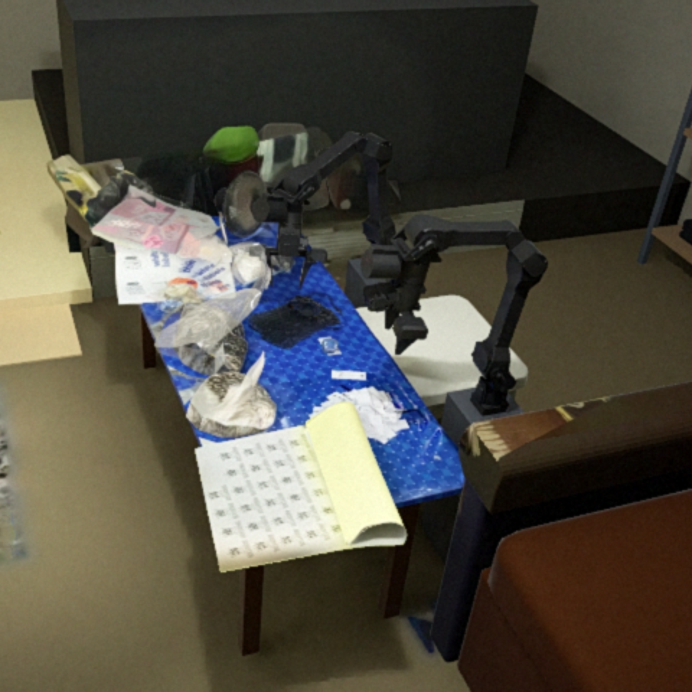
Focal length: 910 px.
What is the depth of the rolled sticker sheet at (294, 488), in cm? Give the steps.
Physical span: about 34.4 cm
Edge pixels: (207, 507), (380, 471)
Span in the image = sqrt((380 - 207)^2 + (507 - 471)^2) = 177 px
Depth = focal length * physical span / span in the image = 910 * 34.4 / 177 = 176.9 cm
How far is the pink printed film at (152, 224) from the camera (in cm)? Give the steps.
Physical span: about 31.0 cm
Edge pixels: (102, 218), (214, 232)
Span in the image = sqrt((214 - 102)^2 + (232 - 218)^2) = 113 px
Depth = focal length * physical span / span in the image = 910 * 31.0 / 113 = 249.6 cm
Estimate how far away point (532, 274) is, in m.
1.826
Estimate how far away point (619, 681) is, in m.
1.512
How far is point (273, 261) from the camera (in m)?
2.467
